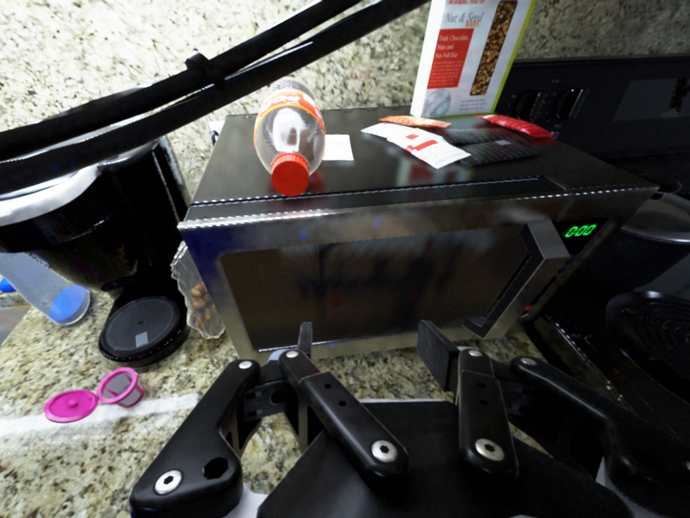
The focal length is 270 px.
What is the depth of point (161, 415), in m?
0.394
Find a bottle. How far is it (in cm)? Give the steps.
Pixel: (287, 106)
Edge pixels: (255, 126), (324, 126)
Apparent span = 324 − 255 = 69 px
True span ≈ 6.6 cm
Distance from the camera = focal length × true span ÷ apparent span = 270 × 6.6 ÷ 69 = 25.8 cm
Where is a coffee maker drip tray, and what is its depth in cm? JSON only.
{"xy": [135, 329], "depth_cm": 45.4}
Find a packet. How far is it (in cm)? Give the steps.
Pixel: (488, 137)
Edge pixels: (441, 136), (525, 136)
Apparent span = 525 − 441 = 84 px
True span ≈ 12.1 cm
Distance from the camera = focal length × true span ÷ apparent span = 270 × 12.1 ÷ 84 = 38.9 cm
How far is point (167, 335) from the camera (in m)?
0.448
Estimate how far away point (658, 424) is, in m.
0.328
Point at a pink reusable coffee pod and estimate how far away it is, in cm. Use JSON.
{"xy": [75, 404], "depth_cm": 34.5}
